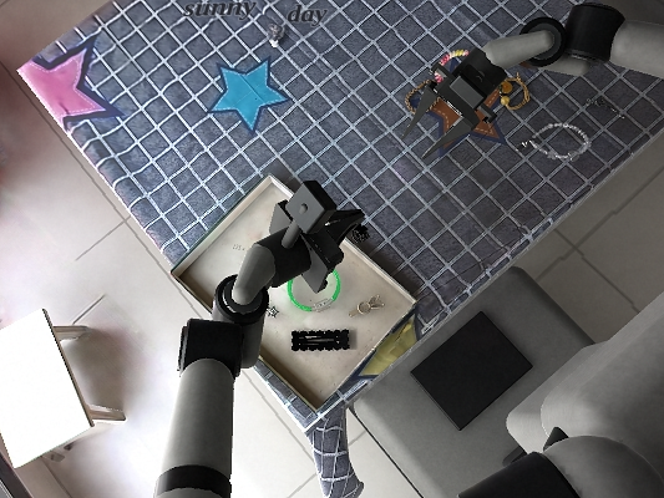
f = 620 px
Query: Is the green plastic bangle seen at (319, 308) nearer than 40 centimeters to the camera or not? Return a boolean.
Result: false
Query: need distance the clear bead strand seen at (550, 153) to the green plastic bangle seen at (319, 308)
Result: The distance separating the clear bead strand seen at (550, 153) and the green plastic bangle seen at (319, 308) is roughly 41.7 centimeters.
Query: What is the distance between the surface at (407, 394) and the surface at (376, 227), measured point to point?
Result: The 3D distance between the surface at (407, 394) and the surface at (376, 227) comes to 47.4 centimeters.
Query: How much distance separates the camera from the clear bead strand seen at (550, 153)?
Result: Along the camera's viewing axis, the clear bead strand seen at (550, 153) is 94.5 centimeters out.
